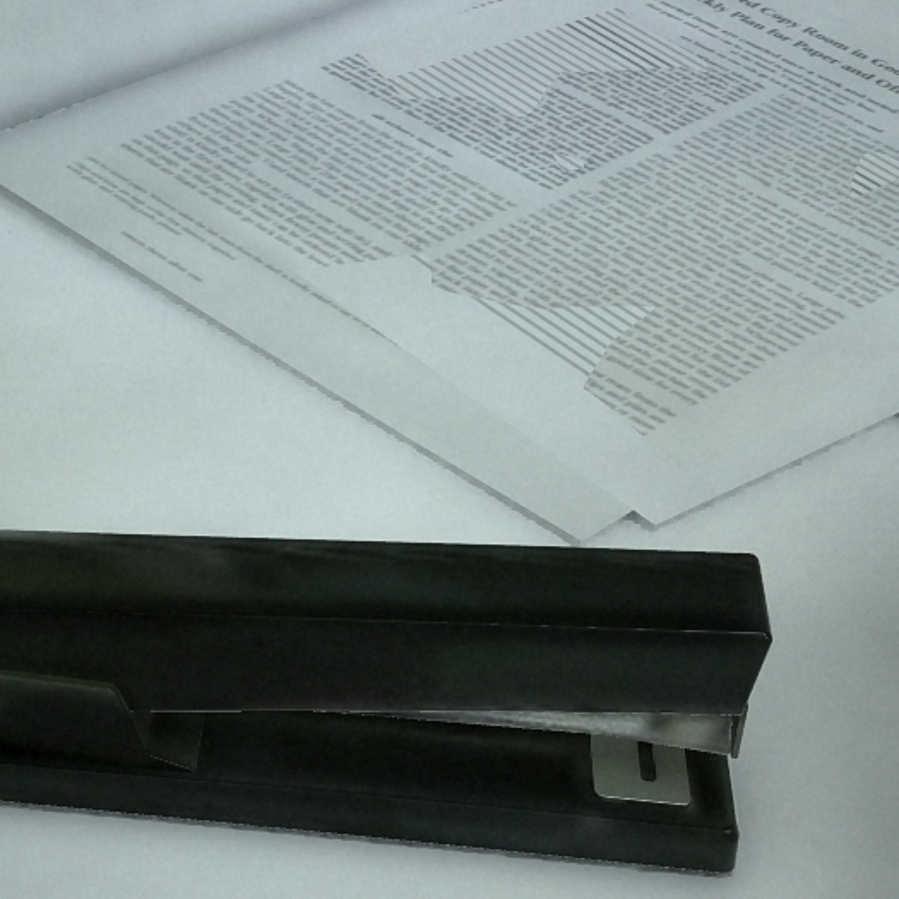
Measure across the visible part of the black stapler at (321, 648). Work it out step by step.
Actual size ~ 5.6 cm
Endpoints: (303, 830), (332, 539)
Apparent size = sqrt((332 - 303)**2 + (830 - 539)**2) = 292 px
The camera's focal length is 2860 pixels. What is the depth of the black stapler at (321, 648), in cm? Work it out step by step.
Distance from the camera = focal length * actual size / apparent size = 2860 * 5.6 / 292 = 54.8 cm
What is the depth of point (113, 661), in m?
0.536
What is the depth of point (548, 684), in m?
0.536
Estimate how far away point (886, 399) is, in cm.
70.0
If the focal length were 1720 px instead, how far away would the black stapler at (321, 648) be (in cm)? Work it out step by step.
Distance from the camera = focal length * actual size / apparent size = 1720 * 5.6 / 292 = 33.0 cm
